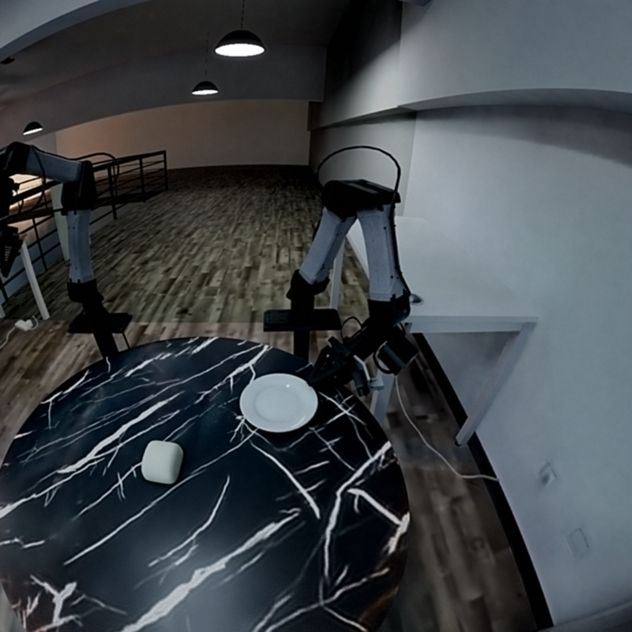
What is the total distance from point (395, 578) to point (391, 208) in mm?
605

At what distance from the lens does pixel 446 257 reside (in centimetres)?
126.8

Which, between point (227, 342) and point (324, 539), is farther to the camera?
point (227, 342)

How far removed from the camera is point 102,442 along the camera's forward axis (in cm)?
46.4

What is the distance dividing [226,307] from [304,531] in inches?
79.59

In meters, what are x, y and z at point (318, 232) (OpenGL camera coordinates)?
(0.005, 0.181, -0.653)

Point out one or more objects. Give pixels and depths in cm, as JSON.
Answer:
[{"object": "white plate", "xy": [292, 407], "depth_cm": 59.1}]

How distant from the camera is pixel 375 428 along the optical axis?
0.559m

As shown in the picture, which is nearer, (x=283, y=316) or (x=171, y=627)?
(x=171, y=627)

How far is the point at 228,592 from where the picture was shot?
28.9 centimetres

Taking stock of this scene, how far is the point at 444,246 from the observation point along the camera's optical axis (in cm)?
140.0

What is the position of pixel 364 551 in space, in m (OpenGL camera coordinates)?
(0.071, -0.344, -0.357)

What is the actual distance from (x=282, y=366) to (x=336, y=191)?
397 mm

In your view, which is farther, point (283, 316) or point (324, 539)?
point (283, 316)

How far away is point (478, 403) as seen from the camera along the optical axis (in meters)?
1.183

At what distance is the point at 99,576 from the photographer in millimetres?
257

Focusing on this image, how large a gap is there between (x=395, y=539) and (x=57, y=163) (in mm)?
1014

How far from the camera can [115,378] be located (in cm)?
61.1
